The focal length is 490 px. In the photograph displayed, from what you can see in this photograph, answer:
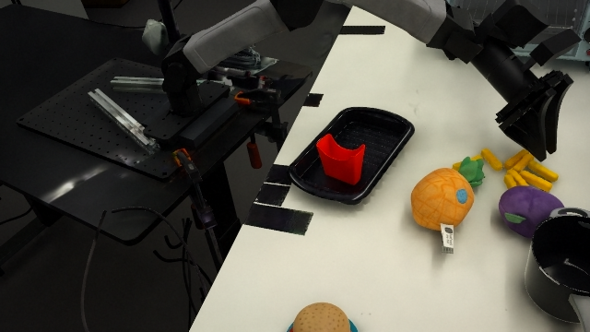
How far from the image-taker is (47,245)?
75.23 inches

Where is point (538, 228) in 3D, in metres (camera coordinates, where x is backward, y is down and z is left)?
(-0.625, 0.079, -0.308)

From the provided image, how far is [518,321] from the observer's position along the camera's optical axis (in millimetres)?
626

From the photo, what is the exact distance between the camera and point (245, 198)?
198.2 centimetres

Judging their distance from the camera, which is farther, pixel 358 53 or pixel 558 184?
pixel 358 53

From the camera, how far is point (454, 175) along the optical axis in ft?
2.371

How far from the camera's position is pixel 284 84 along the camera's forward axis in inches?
43.92

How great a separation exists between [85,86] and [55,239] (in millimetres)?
997

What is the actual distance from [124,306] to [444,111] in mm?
1246

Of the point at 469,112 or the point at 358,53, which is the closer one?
the point at 469,112

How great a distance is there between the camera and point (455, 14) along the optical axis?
77.4 cm

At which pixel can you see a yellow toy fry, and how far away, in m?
(536,169), 0.808 m

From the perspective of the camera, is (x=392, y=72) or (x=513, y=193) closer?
(x=513, y=193)

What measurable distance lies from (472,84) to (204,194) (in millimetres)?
615

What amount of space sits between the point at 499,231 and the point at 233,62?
2.335 ft

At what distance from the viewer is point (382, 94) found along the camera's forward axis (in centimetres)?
104.1

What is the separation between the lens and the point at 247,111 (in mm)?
1049

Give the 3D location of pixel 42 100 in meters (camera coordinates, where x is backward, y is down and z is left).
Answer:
(-1.166, -0.153, 0.595)
